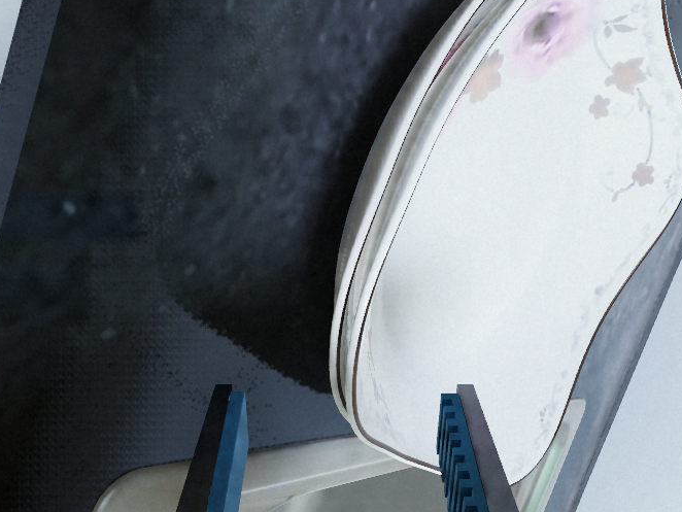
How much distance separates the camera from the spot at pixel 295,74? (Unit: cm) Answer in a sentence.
In camera coordinates, the spot at pixel 295,74 has a depth of 17.7 cm.
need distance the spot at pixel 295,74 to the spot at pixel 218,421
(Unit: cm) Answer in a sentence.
The 3D distance between the spot at pixel 295,74 and the spot at pixel 218,421 comes to 9.2 cm.
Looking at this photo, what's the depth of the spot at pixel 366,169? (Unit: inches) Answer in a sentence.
In this image, the depth of the spot at pixel 366,169 is roughly 7.1 in.
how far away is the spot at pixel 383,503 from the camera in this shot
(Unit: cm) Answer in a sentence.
In this image, the depth of the spot at pixel 383,503 is roughly 52.2 cm.
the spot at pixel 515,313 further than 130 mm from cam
Yes.
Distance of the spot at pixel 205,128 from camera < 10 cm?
No.
